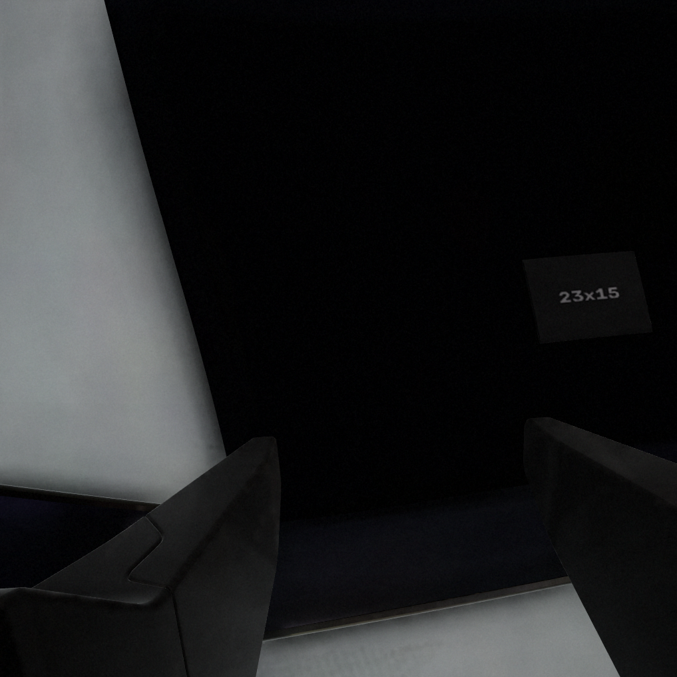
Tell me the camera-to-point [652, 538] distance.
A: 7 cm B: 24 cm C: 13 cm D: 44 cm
A
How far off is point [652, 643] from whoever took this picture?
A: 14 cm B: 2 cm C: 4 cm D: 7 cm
D
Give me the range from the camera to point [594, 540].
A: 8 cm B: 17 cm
A
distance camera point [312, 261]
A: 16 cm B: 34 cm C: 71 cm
A
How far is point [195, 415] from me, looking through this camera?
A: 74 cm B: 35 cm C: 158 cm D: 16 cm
D
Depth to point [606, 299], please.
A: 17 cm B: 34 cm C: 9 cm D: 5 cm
A
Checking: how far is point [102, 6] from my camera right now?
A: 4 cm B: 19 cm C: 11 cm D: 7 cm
B
